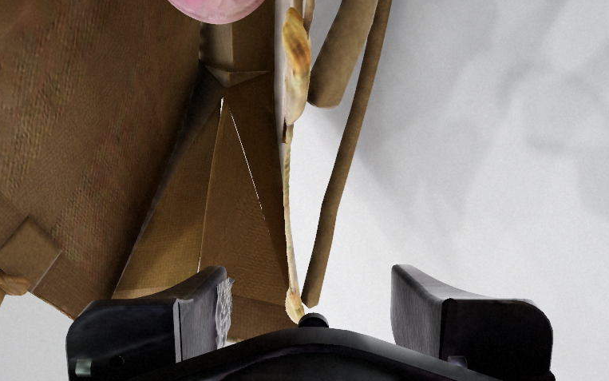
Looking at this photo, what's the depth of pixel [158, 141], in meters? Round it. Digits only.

0.40

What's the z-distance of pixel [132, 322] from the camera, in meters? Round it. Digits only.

0.12

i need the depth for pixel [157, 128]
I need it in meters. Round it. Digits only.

0.39

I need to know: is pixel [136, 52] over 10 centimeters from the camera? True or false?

True

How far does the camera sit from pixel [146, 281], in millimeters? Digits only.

362

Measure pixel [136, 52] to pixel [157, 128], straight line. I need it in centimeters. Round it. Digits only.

7

